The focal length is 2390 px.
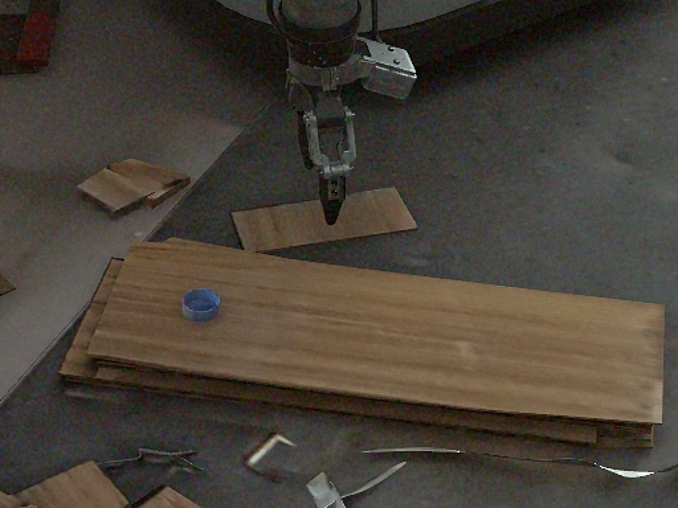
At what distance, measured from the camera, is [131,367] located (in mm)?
1931

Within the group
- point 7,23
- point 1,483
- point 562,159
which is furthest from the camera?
point 7,23

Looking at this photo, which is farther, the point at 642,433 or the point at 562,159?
the point at 562,159

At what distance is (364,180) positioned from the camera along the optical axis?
7.088ft

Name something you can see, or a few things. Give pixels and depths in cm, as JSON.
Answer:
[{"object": "blue cap", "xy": [209, 302], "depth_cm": 197.0}, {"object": "white loose strips", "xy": [327, 498], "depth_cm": 183.0}, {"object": "wood offcut strip", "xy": [286, 218], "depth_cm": 211.0}, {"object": "small wood offcut", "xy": [107, 189], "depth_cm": 212.8}]

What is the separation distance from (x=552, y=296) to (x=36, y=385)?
1.415 ft

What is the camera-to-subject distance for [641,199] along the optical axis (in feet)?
7.020

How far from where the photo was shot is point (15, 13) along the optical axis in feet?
7.745

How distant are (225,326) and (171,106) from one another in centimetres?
36.6

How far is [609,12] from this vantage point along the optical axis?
2.382 metres

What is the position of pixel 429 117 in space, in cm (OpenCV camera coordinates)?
(8.5, -12.9, 223.9)

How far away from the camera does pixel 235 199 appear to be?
213.8cm

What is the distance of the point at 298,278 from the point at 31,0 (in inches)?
21.00

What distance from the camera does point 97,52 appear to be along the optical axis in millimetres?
2322

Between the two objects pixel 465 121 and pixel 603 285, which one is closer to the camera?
pixel 603 285

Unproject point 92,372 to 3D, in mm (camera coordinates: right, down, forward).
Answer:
(-200, 96, 1933)

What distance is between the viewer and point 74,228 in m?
2.103

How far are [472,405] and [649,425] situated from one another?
140mm
